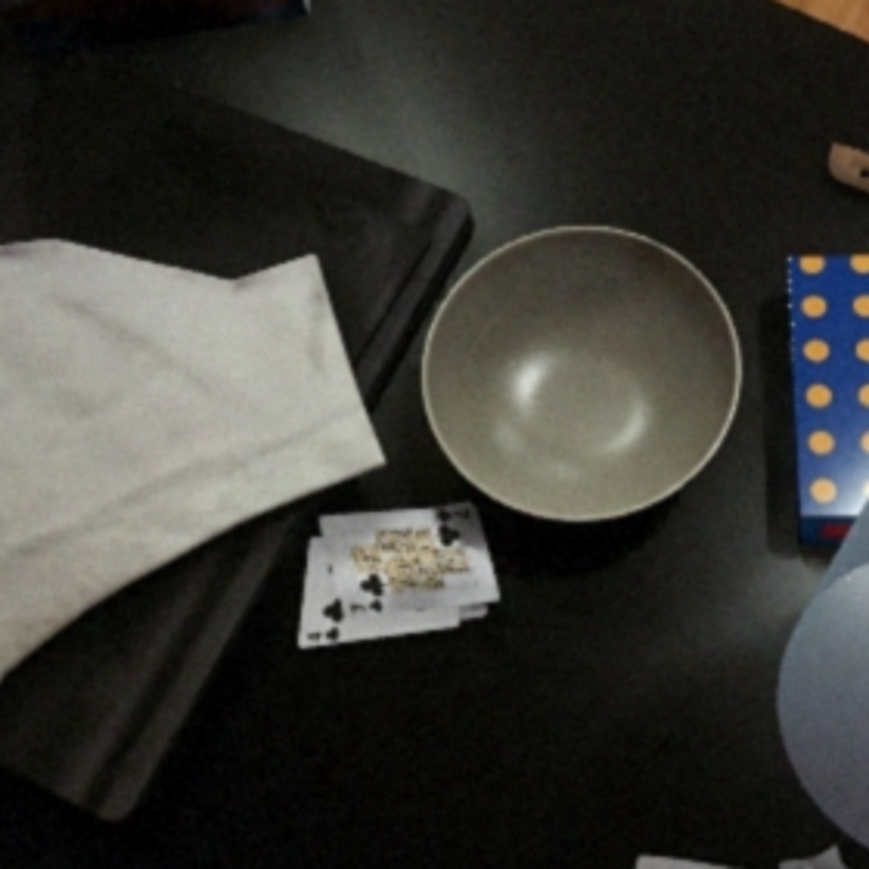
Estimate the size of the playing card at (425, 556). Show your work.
Real size ~ 8.3 cm
Edge pixels: (332, 567), (486, 550)
Size in the image = sqrt((486 - 332)**2 + (567 - 550)**2) = 155 px
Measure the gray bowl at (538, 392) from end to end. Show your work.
Real size ~ 16.8 cm
Edge pixels: (422, 375), (741, 375)
Size in the image = 741 - 422 = 319 px
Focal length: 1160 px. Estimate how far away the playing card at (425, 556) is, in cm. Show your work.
Depth = focal length * real size / size in the image = 1160 * 8.3 / 155 = 62.1 cm
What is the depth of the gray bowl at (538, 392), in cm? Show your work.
Depth = focal length * real size / size in the image = 1160 * 16.8 / 319 = 61.1 cm
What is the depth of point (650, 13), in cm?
73.6
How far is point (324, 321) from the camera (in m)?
0.627
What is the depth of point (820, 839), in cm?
57.9
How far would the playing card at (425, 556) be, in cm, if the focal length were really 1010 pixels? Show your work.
Depth = focal length * real size / size in the image = 1010 * 8.3 / 155 = 54.1 cm
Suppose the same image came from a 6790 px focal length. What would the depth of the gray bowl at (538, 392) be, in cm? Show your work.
Depth = focal length * real size / size in the image = 6790 * 16.8 / 319 = 357.6 cm
